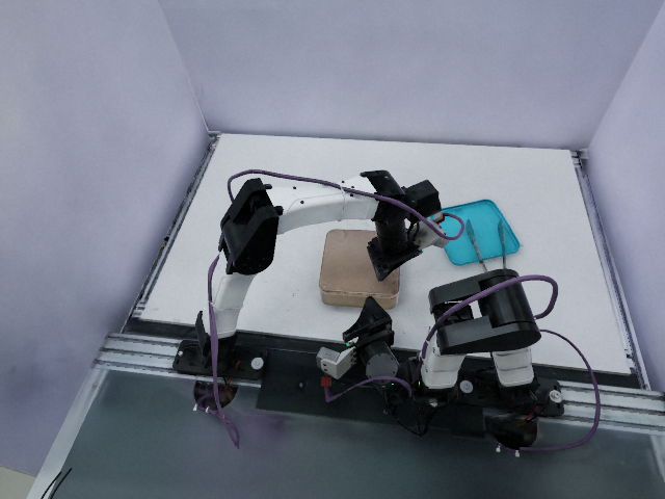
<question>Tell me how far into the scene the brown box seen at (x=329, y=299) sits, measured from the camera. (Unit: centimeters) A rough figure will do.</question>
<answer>Approx. 100 cm.</answer>
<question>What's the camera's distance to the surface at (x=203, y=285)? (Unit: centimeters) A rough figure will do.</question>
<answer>Approx. 109 cm.</answer>
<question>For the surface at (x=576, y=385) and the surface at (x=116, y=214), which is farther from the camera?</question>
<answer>The surface at (x=116, y=214).</answer>
